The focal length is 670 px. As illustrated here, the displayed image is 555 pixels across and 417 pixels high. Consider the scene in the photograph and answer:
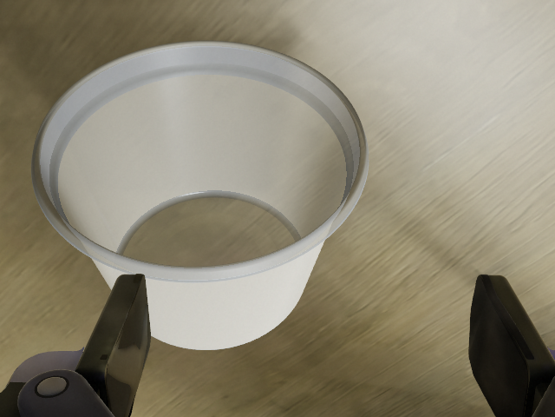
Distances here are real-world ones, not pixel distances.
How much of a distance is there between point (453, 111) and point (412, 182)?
0.134ft

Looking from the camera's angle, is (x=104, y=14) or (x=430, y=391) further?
(x=430, y=391)

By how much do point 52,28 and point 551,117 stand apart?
221 millimetres

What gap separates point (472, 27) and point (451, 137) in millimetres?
53

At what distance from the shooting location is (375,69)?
0.28 meters

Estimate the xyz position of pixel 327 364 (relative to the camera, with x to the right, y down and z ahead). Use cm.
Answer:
(3.0, 9.4, 40.2)

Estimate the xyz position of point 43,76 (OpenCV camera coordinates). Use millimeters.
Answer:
(-98, -56, 280)

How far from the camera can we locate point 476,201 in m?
0.33

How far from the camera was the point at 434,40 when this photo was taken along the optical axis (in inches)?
10.95

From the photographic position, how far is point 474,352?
0.514 ft

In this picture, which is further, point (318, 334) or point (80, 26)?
point (318, 334)

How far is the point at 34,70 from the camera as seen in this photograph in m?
0.28

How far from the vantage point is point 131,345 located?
0.477ft

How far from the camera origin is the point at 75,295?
0.36 meters

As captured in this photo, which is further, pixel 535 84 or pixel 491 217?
pixel 491 217

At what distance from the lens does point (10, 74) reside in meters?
0.28

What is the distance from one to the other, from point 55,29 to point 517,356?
0.717 feet

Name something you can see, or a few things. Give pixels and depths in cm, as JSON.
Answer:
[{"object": "plastic cup", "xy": [183, 180], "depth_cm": 31.1}]
